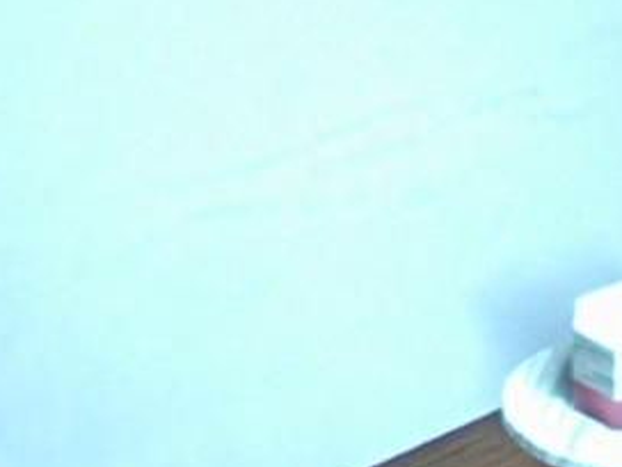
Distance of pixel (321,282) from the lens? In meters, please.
1.21
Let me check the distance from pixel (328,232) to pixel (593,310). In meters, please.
0.47
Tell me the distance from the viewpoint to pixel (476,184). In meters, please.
1.25
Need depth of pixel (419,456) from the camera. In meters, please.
1.27
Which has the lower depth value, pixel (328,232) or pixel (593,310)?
pixel (593,310)
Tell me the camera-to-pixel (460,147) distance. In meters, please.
1.23
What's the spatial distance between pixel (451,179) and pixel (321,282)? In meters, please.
0.07
